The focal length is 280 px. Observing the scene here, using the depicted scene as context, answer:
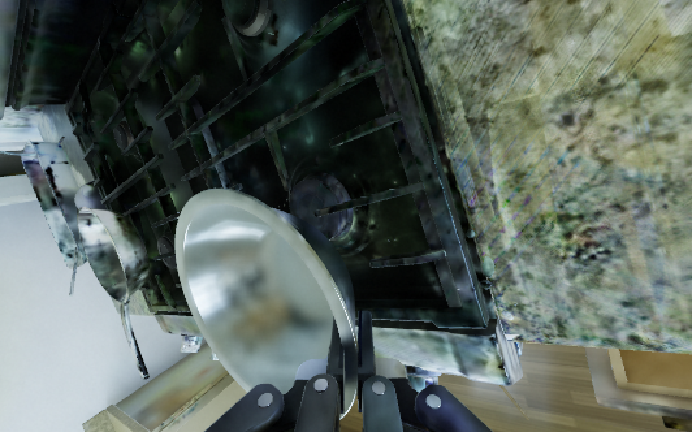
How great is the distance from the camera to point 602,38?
0.492 ft

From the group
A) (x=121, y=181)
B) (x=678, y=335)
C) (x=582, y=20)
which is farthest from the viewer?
(x=121, y=181)

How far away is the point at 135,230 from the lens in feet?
1.785

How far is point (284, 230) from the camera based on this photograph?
0.119 meters

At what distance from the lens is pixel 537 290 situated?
0.214 meters

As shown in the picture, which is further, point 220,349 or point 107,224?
point 107,224

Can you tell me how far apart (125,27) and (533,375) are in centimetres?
165.2

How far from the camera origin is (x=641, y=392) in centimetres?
36.5

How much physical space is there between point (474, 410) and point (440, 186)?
1625 millimetres

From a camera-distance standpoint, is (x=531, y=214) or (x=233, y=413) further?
(x=531, y=214)

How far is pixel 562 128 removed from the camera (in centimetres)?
17.4

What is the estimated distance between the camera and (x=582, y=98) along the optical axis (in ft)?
0.536

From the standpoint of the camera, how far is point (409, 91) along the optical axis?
20.1 cm

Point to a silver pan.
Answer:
[109, 250]

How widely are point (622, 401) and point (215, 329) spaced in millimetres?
520

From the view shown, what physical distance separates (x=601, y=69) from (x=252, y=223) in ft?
0.781

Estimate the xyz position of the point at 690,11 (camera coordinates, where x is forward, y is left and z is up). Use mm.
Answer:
(129, -180, 107)

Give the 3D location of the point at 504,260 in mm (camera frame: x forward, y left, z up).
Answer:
(221, -130, -36)
